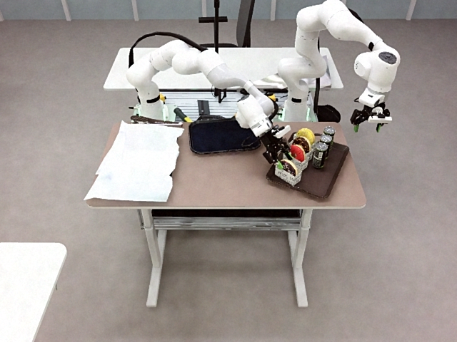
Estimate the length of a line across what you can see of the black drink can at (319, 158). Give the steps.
Real size: about 12.6 cm
Edges: (317, 169), (322, 142)
Size in pixels = sqrt((322 - 317)^2 + (169 - 142)^2) = 27 px
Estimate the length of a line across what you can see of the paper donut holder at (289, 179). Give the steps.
Real size: about 12.0 cm
Edges: (274, 174), (300, 177)
Size in pixels = sqrt((300 - 274)^2 + (177 - 174)^2) = 26 px
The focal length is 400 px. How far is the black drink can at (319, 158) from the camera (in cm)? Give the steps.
Distance from the camera = focal length * real size / size in pixels = 400 * 12.6 / 27 = 186.7 cm
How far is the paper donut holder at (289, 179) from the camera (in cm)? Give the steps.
Distance from the camera = focal length * real size / size in pixels = 400 * 12.0 / 26 = 184.6 cm
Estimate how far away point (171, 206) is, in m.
1.69
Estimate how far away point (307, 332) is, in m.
2.19
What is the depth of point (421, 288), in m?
2.39
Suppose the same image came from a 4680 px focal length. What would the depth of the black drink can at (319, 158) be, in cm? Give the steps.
Distance from the camera = focal length * real size / size in pixels = 4680 * 12.6 / 27 = 2184.0 cm
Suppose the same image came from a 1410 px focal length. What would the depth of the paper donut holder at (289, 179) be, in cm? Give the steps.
Distance from the camera = focal length * real size / size in pixels = 1410 * 12.0 / 26 = 650.8 cm
